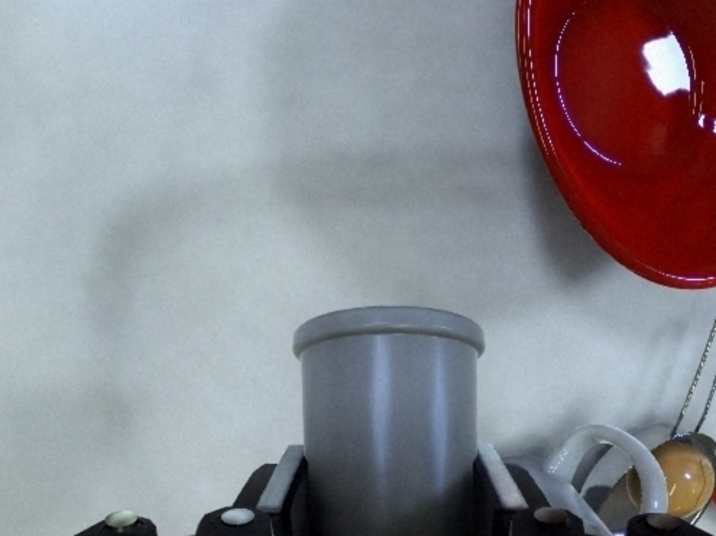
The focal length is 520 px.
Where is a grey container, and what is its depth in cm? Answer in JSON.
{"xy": [395, 364], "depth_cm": 10.1}
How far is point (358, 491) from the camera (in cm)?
9.7
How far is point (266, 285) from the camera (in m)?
0.19
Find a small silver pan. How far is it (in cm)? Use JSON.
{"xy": [650, 439], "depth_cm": 24.9}
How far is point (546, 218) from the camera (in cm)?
20.8
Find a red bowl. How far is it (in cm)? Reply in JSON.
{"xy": [627, 93], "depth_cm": 18.9}
